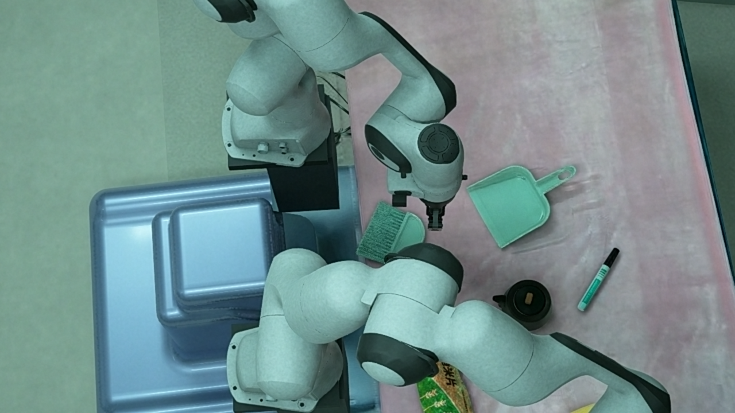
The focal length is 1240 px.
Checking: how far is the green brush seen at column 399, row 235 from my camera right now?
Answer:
2.47 m
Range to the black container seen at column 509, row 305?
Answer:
2.37 m
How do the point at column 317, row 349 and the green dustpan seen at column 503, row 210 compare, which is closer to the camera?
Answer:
the point at column 317, row 349
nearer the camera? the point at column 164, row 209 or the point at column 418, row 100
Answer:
the point at column 418, row 100
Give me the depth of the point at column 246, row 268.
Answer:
2.44 m
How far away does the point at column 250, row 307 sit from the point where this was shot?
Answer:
2.51 m
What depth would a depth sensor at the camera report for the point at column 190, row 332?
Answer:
2.57 m
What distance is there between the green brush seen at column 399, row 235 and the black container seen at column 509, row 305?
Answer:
0.26 m
